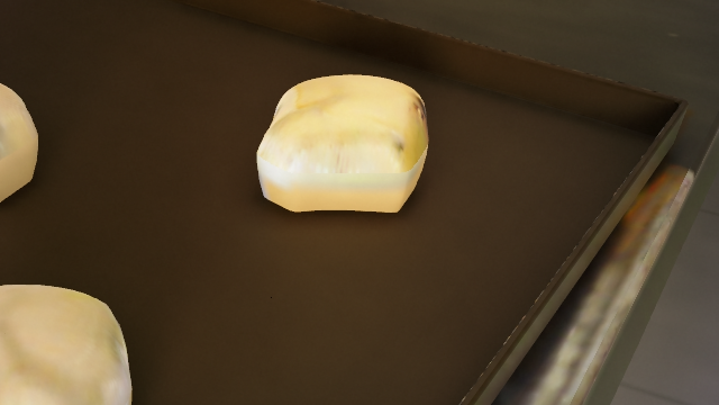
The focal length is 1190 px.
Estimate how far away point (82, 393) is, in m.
0.19
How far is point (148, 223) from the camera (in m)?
0.28
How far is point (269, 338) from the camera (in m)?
0.24
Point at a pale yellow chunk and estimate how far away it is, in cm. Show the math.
Pixel: (345, 124)
Opposite edges: (261, 142), (427, 144)
Span in the image = √((427 − 261)² + (144 − 142)²) = 166 px
Real span ≈ 4.0 cm
Distance = focal length × real span ÷ span in the image = 1190 × 4.0 ÷ 166 = 28.7 cm
